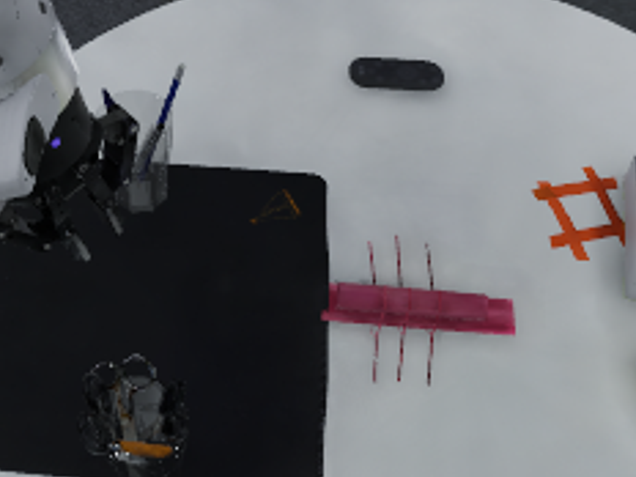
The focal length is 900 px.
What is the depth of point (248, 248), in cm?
92.9
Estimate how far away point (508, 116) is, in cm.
108.9
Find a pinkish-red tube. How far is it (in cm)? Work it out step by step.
Position in the image: (497, 319)
Edges: (329, 283), (493, 334)
Size in the image = √((493 - 329)² + (334 - 283)²) = 172 px
Real size ≈ 17.6 cm
Distance from the camera = focal length · real size / size in the image = 900 · 17.6 / 172 = 92.1 cm
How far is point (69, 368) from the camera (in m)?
0.824
